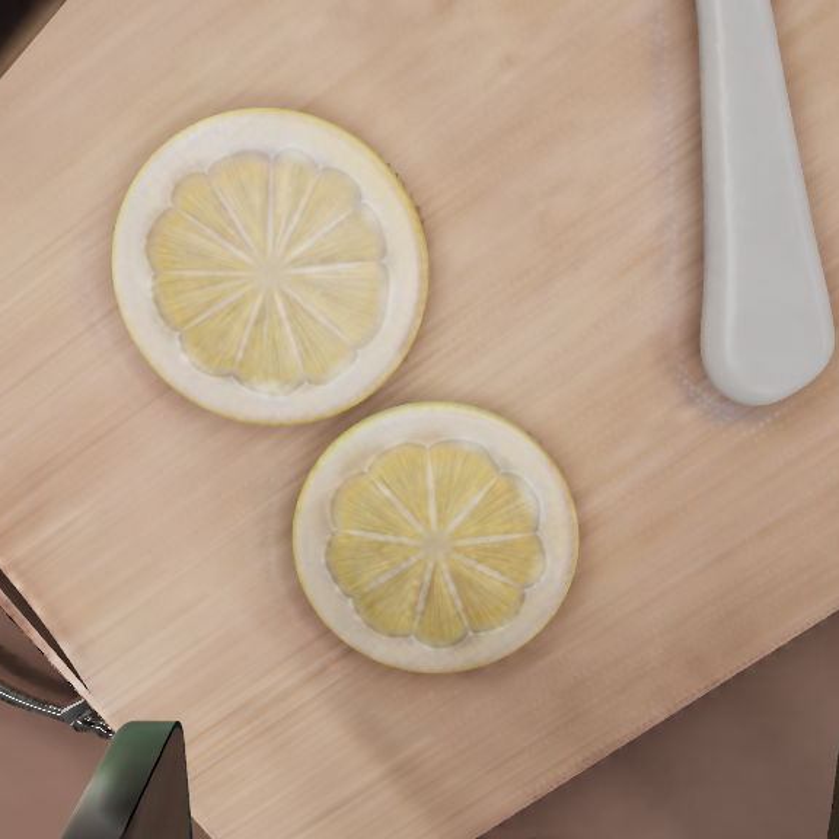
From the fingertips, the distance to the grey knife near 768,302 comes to 104mm.
